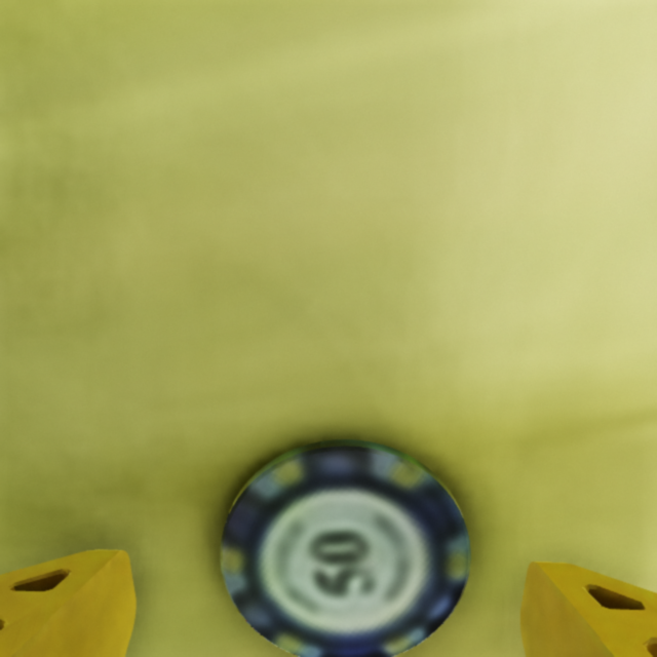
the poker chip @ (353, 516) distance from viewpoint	0.09 meters
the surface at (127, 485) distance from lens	0.10 meters
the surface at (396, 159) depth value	0.08 meters
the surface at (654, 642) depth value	0.06 meters
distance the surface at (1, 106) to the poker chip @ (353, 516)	0.08 meters
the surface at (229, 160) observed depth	0.08 meters
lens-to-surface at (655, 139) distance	0.08 meters
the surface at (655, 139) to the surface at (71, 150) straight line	0.08 meters
